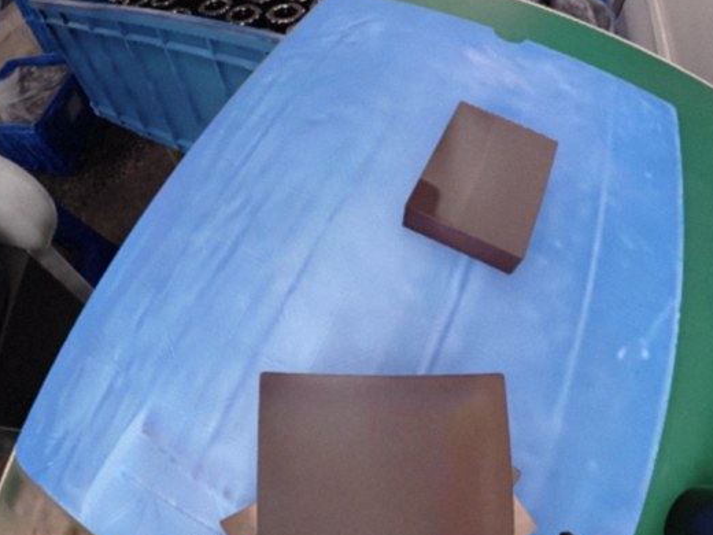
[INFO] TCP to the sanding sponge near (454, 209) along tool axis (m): 0.14
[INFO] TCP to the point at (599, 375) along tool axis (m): 0.11
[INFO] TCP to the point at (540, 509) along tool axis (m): 0.07
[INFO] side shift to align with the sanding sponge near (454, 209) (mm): right 45
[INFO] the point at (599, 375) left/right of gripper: right
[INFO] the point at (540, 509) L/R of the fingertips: right
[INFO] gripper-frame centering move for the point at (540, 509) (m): right 0.09; down 0.06
